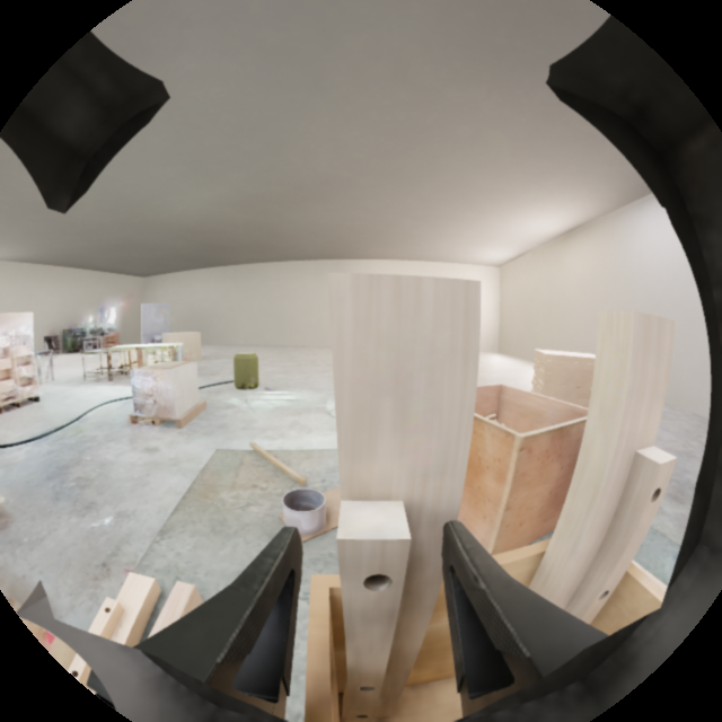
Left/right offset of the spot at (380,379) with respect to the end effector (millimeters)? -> Right by 2 mm.
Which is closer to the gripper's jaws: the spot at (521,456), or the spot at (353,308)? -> The spot at (353,308).
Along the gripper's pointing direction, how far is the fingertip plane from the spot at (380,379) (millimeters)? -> 18 mm.
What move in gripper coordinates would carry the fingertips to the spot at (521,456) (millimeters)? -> Right by 217 mm, down by 159 mm, forward by 226 mm.
